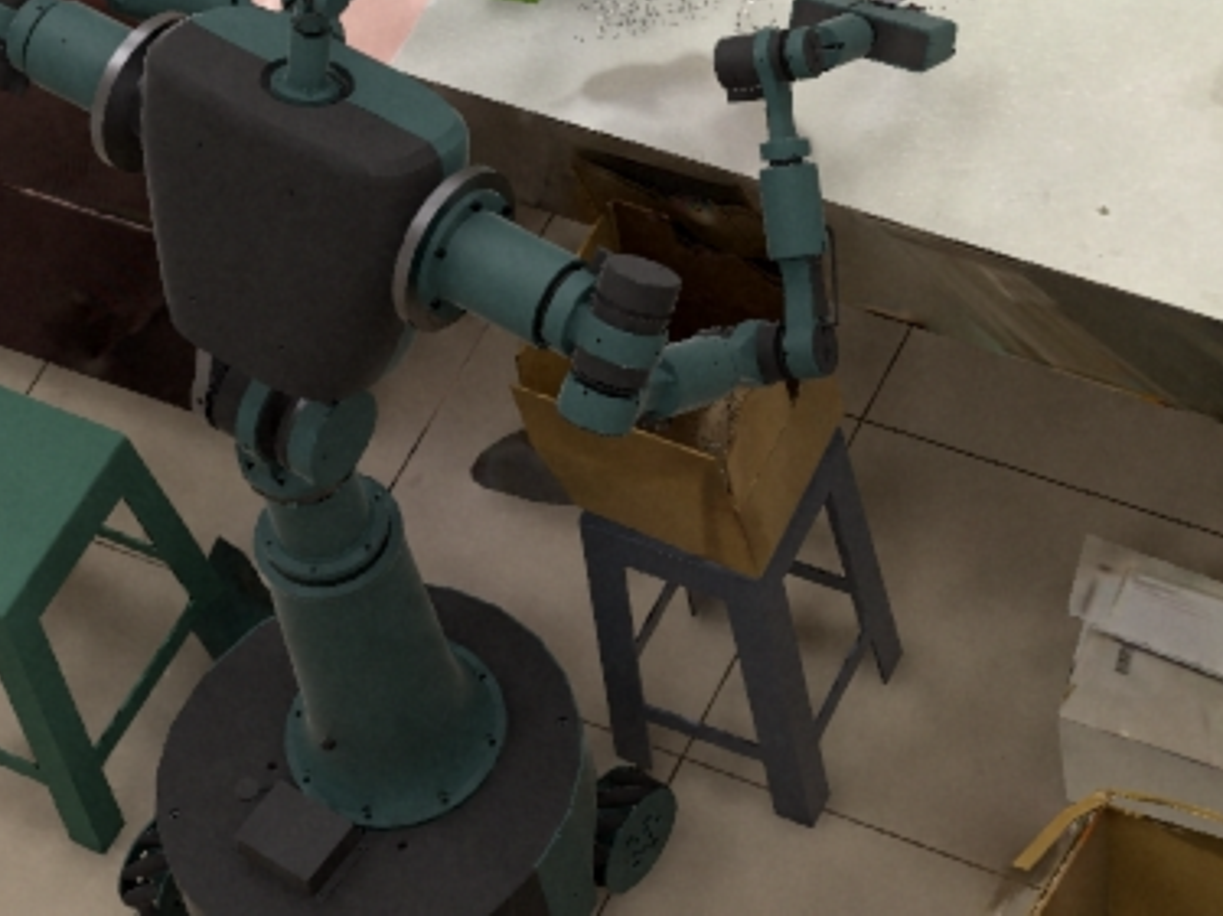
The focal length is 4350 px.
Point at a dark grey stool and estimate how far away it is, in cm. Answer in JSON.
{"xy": [774, 728], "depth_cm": 486.2}
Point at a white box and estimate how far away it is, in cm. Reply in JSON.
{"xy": [1175, 705], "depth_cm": 480.0}
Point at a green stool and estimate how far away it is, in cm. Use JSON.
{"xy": [11, 484], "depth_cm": 492.4}
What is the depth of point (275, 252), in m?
4.141
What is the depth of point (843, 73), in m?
4.553
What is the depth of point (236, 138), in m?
4.108
